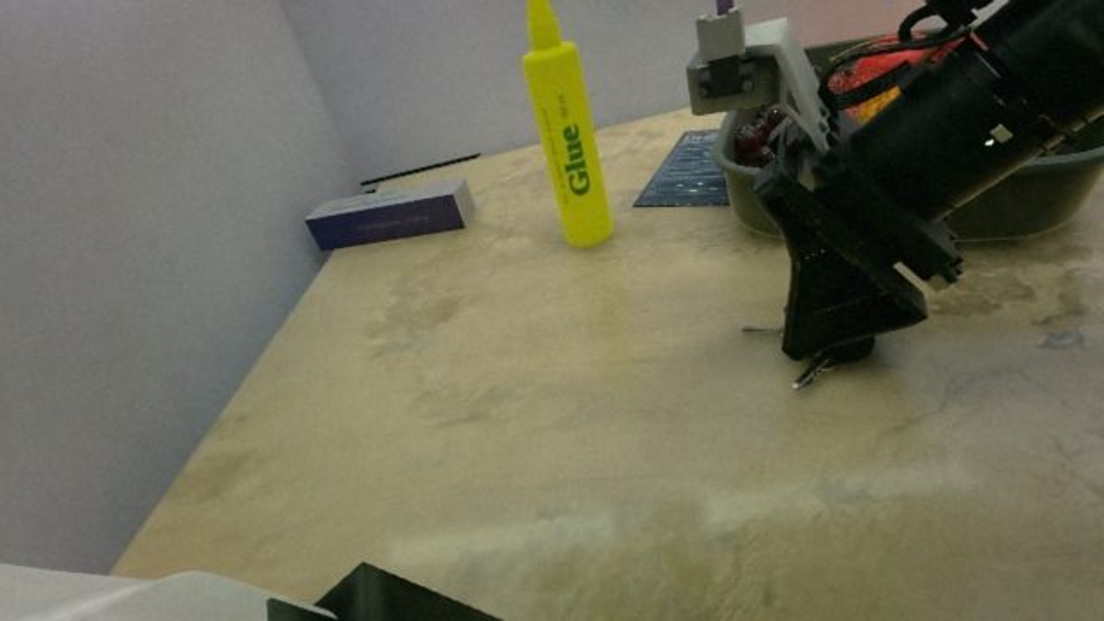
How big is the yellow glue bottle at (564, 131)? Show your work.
Physical size ≈ 16.7 cm
Edges: (548, 48), (588, 246)
Size in the image = √((588 − 548)² + (246 − 48)²) = 202 px
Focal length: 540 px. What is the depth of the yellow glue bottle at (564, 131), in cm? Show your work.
Distance from the camera = focal length × physical size / size in the image = 540 × 16.7 / 202 = 44.6 cm
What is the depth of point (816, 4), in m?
0.689
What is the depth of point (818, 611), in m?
0.212
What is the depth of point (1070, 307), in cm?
30.5
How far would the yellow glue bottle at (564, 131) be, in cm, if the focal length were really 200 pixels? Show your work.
Distance from the camera = focal length × physical size / size in the image = 200 × 16.7 / 202 = 16.5 cm
